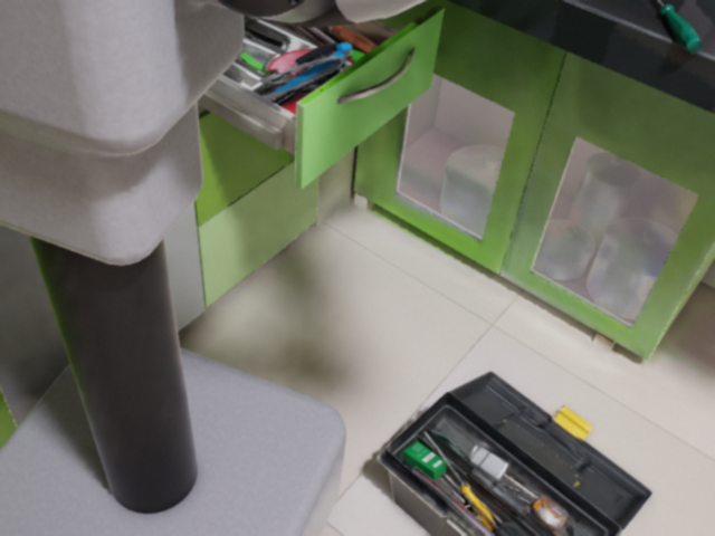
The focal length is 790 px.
The direct distance between the small green box seen at (434, 469) and the green drawer seen at (348, 95) works out to 2 ft.
Measured from the camera, the small green box seen at (434, 469) is 5 ft away.
The estimated distance from the black toolbox seen at (502, 410) to the green handled screwdriver seen at (671, 18) is 3 ft.
The green handled screwdriver seen at (671, 18) has a depth from the camera of 3 ft.
From the viewpoint of this photo, the green drawer seen at (348, 95) is 4 ft away.
